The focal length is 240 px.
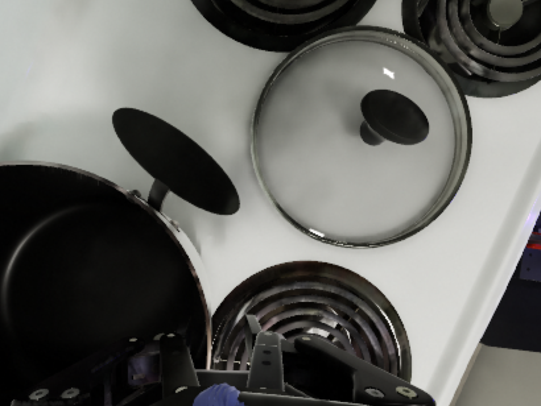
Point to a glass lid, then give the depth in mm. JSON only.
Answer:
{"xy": [351, 135], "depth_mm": 278}

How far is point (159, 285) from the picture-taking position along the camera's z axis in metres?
0.217

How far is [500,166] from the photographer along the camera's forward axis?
35.1cm

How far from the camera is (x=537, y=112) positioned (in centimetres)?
37.2

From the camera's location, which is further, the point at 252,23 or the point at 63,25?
the point at 252,23

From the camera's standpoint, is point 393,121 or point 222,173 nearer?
point 222,173

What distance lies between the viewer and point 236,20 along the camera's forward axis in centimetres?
34.2

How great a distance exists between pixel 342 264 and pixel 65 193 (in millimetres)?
287

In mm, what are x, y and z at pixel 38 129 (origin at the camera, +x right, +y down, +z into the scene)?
(-254, -78, 224)

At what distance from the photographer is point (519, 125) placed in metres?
0.364

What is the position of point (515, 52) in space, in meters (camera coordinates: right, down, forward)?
(0.232, -0.143, 0.359)

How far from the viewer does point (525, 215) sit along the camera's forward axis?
1.103 ft

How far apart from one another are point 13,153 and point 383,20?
42.1 cm

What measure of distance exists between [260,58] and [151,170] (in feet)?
0.682

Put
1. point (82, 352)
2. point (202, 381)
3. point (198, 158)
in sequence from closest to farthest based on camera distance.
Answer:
1. point (202, 381)
2. point (198, 158)
3. point (82, 352)

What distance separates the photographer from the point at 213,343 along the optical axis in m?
0.232

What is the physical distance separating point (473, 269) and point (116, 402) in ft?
1.213

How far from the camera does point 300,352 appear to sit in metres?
0.117
